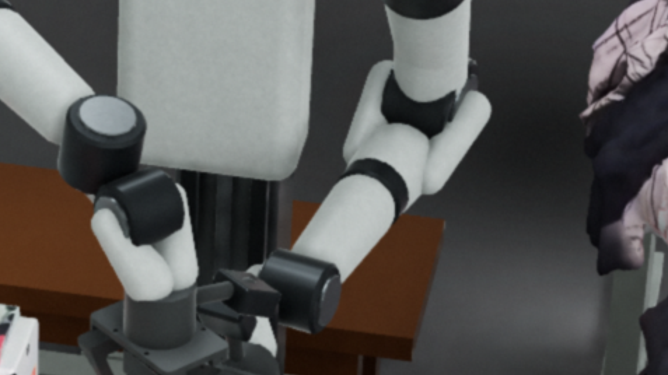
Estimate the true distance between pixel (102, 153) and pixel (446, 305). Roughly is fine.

Close to 202 centimeters.

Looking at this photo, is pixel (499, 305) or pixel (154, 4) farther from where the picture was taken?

Pixel (499, 305), by depth.

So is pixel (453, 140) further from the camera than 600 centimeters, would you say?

no

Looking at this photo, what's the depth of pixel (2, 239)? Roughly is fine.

Looks like 424 centimeters.

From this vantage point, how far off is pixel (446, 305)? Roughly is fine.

Approximately 498 centimeters.

